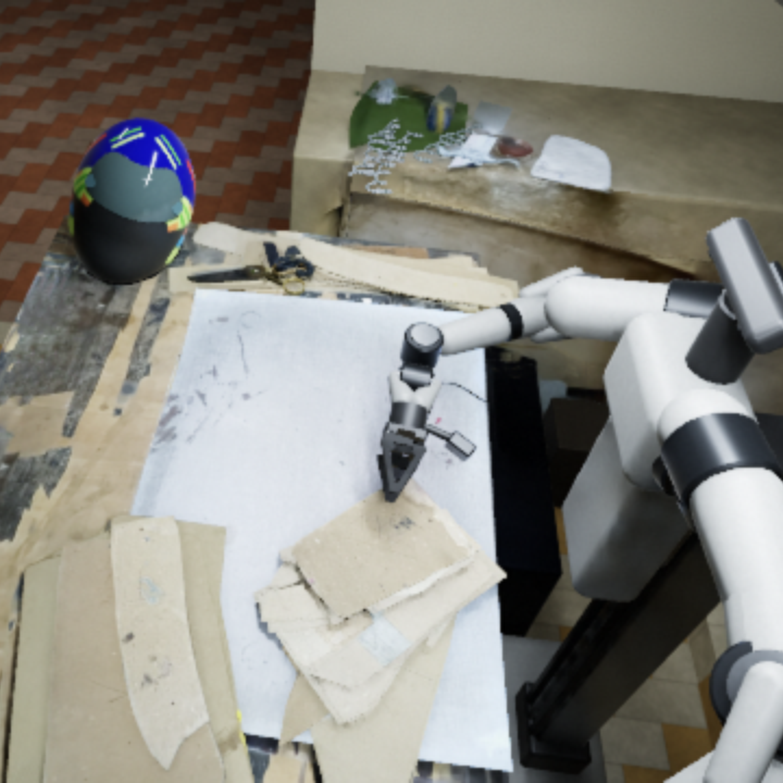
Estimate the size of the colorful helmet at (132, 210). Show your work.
Actual span ≈ 31.9 cm
Edges: (132, 120), (132, 284)
Span in the image = 284 - 120 = 164 px
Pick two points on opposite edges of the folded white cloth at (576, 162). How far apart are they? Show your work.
Actual span ≈ 15.8 cm
Edges: (540, 156), (611, 168)
Span in the image = √((611 - 540)² + (168 - 156)²) = 72 px
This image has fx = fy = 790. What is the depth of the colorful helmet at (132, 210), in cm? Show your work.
Depth = focal length · actual span / span in the image = 790 · 31.9 / 164 = 153.7 cm
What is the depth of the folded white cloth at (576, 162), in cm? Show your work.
Depth = focal length · actual span / span in the image = 790 · 15.8 / 72 = 173.4 cm
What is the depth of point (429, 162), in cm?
179.9
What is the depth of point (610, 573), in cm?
107.9
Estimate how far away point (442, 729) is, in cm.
102.6
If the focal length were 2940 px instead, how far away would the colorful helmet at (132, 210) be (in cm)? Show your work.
Depth = focal length · actual span / span in the image = 2940 · 31.9 / 164 = 571.9 cm
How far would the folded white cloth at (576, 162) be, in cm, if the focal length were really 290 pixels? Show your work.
Depth = focal length · actual span / span in the image = 290 · 15.8 / 72 = 63.6 cm
